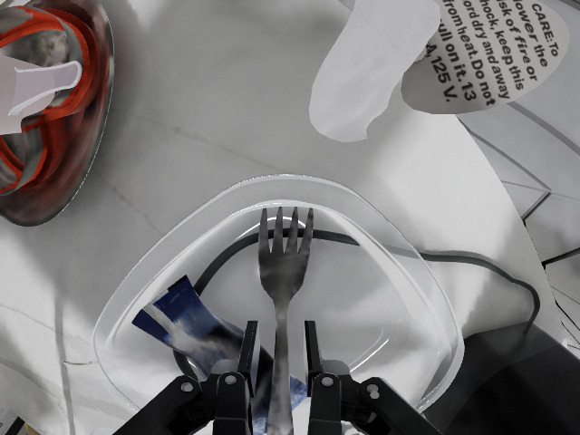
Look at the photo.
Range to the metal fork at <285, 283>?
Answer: Looking through the camera, the metal fork at <285, 283> is about 141 mm away.
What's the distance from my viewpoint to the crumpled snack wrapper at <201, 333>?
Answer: Looking through the camera, the crumpled snack wrapper at <201, 333> is about 128 mm away.
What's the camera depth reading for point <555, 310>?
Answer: Point <555, 310> is at a depth of 185 mm.
